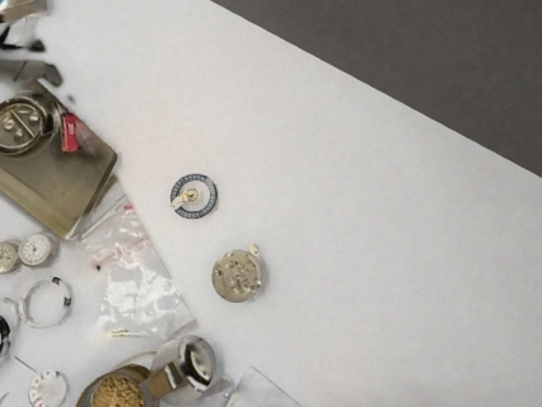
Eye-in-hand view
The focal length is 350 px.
<question>Tell me the distance from the viewpoint to the main plate at [244, 270].
[A] 4.7 in [B] 7.0 in</question>
<answer>B</answer>
<question>What's the grasp width for the main plate at [244, 270]?
[A] 0.5 in [B] 1.1 in</question>
<answer>B</answer>
<question>What's the distance from my viewpoint to the olive tray at [20, 163]?
[A] 7.5 in [B] 3.6 in</question>
<answer>A</answer>
